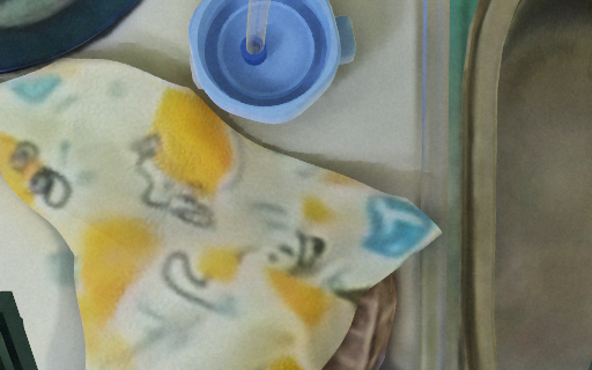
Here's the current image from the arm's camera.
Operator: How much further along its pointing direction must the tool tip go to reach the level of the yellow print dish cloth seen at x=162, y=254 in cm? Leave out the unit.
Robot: 14.6
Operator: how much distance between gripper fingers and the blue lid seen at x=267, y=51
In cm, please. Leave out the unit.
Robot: 21.3
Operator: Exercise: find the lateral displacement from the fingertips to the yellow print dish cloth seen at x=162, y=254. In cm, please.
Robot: left by 5.7
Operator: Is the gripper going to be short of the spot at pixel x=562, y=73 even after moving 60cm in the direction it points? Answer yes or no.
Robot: no
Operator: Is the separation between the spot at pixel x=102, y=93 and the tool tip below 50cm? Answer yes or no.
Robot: yes
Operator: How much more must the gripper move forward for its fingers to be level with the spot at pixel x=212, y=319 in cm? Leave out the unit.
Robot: 11.9
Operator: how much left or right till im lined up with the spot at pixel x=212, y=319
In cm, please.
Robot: left by 3.5
